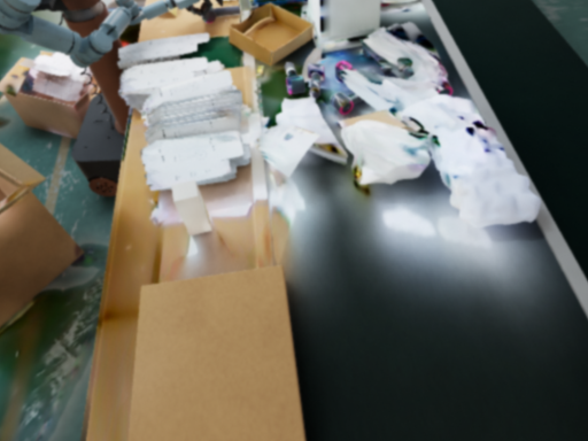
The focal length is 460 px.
Tell me which of the white flat box @ 155,47 and the spot at 310,118 sits nearer to the lens.

The spot at 310,118

What is the Euclidean distance between the spot at 92,8 and the white flat box @ 155,47?

Roughly 0.8 feet

Determine the distance from the spot at 583,302 to the spot at 310,118.

Roughly 2.8 feet

Along the viewing direction, how far away is the spot at 270,62?

Roughly 5.3 feet

Estimate the camera's range to the spot at 583,302.

Roughly 3.5 feet

Estimate the distance from the camera to the spot at 92,8.

Roughly 5.3 feet

